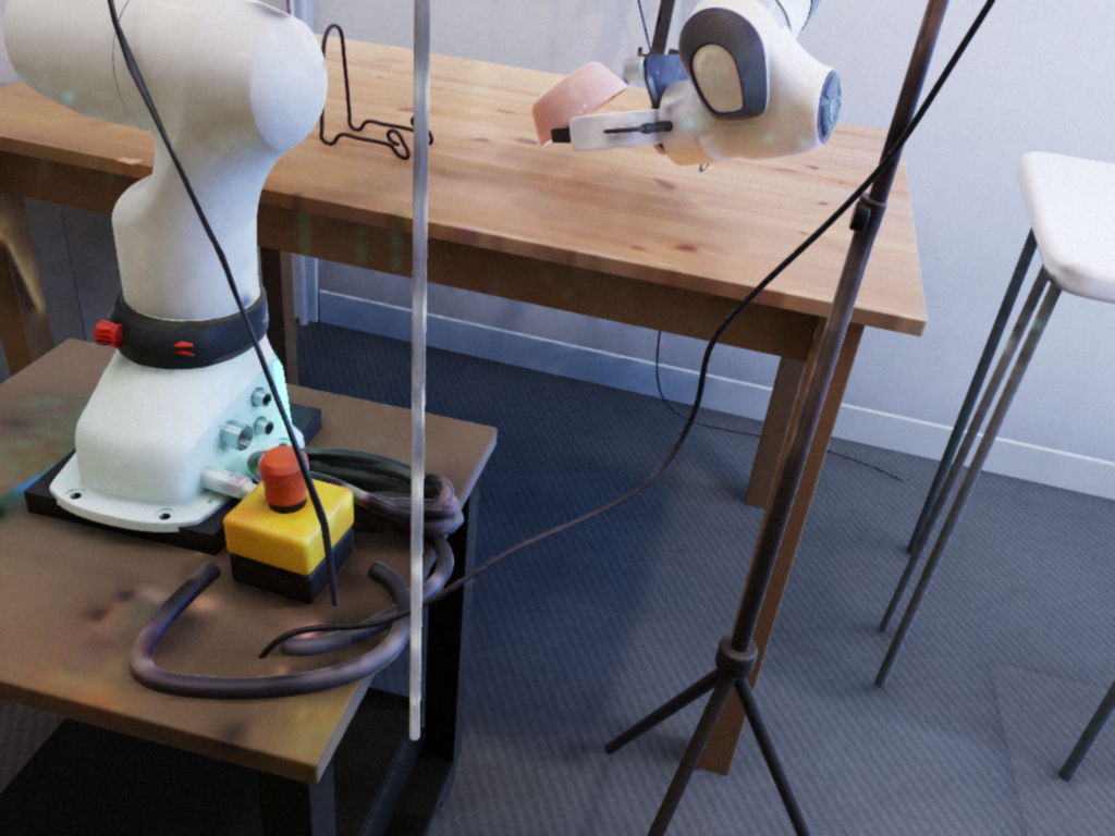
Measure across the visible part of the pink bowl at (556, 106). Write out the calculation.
Actual size ≈ 11.2 cm
Edge pixels: (534, 125), (612, 72)
Apparent size = √((612 - 534)² + (125 - 72)²) = 94 px
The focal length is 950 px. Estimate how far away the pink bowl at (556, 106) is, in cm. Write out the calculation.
Distance = focal length × actual size / apparent size = 950 × 11.2 / 94 = 113.2 cm
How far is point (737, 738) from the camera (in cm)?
128.7
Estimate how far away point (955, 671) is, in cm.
154.9
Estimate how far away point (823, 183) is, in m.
1.243
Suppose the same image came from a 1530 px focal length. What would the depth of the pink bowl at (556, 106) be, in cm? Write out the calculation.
Distance = focal length × actual size / apparent size = 1530 × 11.2 / 94 = 182.3 cm
